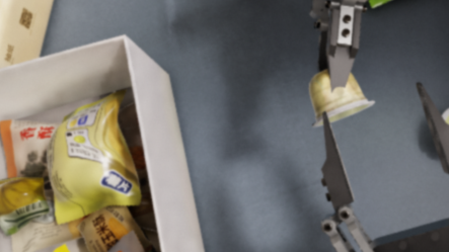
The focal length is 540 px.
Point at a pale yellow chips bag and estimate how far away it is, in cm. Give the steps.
Pixel: (78, 183)
Edges: (83, 106), (98, 209)
Size in the image = sqrt((98 - 83)^2 + (209 - 106)^2) = 104 px
Real size: about 10.0 cm
Distance = focal length * real size / size in the image = 540 * 10.0 / 104 = 51.9 cm
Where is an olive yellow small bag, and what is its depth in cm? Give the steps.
Pixel: (8, 201)
Edges: (12, 178), (22, 227)
Size in the image = sqrt((22 - 12)^2 + (227 - 178)^2) = 50 px
Real size: about 4.9 cm
Distance = focal length * real size / size in the image = 540 * 4.9 / 50 = 52.9 cm
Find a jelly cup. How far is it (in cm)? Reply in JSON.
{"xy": [330, 101], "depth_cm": 36.9}
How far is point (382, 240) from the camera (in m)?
0.345
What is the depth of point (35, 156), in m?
0.541
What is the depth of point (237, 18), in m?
0.594
